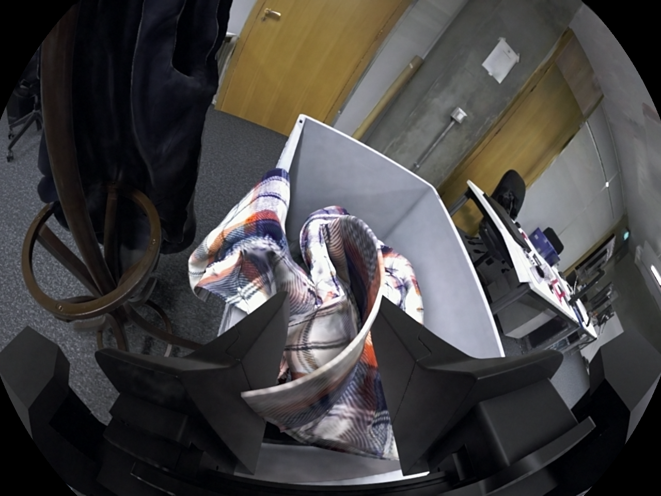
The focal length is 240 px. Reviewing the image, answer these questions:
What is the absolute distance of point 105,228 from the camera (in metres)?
0.339

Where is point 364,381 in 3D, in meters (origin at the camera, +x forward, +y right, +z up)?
(0.108, 0.017, -0.066)

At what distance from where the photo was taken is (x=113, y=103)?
0.197 metres

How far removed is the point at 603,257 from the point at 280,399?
194.7 cm

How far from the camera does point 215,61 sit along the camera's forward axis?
0.251 m

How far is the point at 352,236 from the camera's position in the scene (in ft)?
0.314

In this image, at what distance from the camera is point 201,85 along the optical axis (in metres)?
0.269

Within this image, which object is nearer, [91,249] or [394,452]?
[394,452]

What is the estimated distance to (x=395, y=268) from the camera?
1.785 feet

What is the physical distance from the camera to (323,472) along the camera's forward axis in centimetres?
13.5

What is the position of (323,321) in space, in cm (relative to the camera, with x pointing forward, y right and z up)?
(24.0, -0.7, -7.5)

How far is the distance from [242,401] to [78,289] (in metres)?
1.058

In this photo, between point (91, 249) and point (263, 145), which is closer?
point (91, 249)

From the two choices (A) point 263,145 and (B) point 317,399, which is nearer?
(B) point 317,399

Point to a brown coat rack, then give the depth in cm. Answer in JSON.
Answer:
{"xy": [118, 313], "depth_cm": 40.3}

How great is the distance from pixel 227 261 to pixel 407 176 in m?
0.521

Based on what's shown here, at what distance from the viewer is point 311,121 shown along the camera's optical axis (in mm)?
482

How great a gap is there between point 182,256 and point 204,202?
35.6cm
